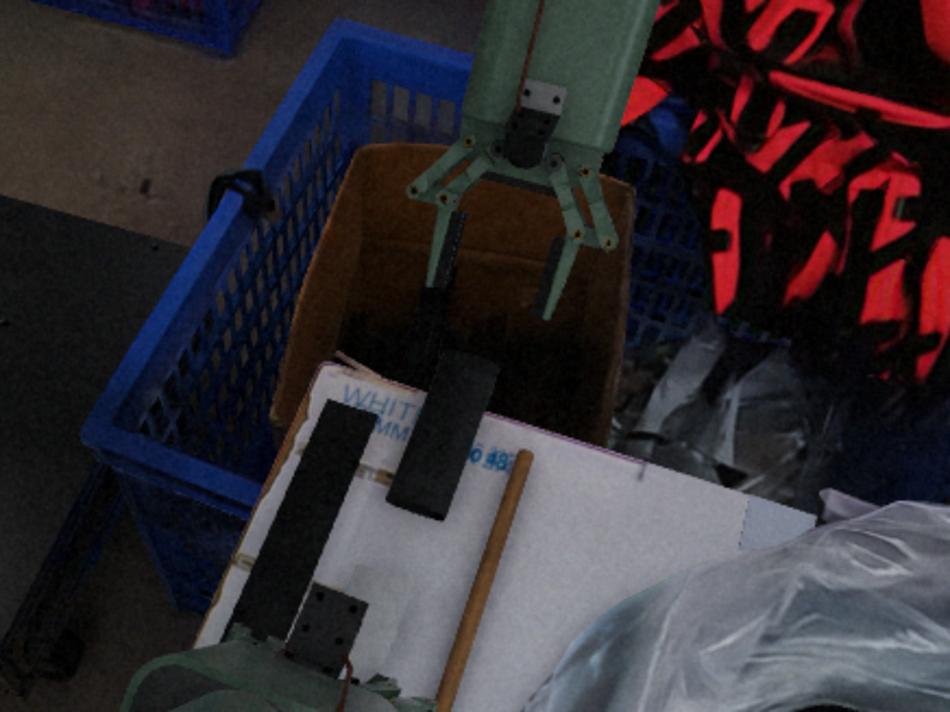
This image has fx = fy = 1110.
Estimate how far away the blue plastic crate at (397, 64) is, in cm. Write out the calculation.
True span ≈ 65.3 cm
Opposite edges: (139, 528), (401, 35)
Apparent span = √((401 − 139)² + (528 − 35)²) = 558 px
Distance = focal length × true span ÷ apparent span = 1110 × 65.3 ÷ 558 = 129.9 cm
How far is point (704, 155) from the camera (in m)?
1.189
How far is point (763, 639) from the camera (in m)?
0.567
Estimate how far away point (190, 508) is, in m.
1.143
